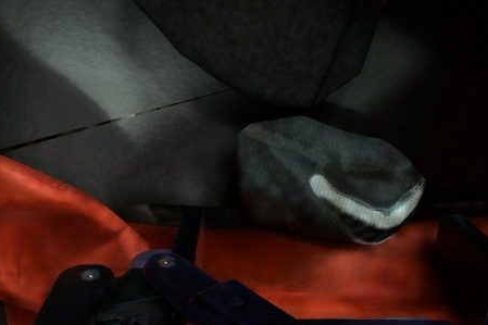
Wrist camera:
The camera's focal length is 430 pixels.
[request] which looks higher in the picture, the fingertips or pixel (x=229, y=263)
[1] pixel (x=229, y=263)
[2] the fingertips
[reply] 2
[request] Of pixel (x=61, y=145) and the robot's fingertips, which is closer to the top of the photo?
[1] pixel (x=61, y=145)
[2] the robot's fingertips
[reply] 1
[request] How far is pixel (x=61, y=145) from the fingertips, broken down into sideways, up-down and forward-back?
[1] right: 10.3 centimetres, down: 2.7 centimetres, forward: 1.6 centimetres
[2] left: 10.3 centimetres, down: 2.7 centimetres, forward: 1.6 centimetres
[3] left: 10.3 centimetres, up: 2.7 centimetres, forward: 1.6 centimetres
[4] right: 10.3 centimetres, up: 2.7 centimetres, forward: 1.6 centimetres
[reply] 3
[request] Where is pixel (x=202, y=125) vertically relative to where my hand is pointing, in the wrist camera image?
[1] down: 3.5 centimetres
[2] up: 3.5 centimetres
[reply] 2
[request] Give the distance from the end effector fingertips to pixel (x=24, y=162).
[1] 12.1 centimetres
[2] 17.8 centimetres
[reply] 1
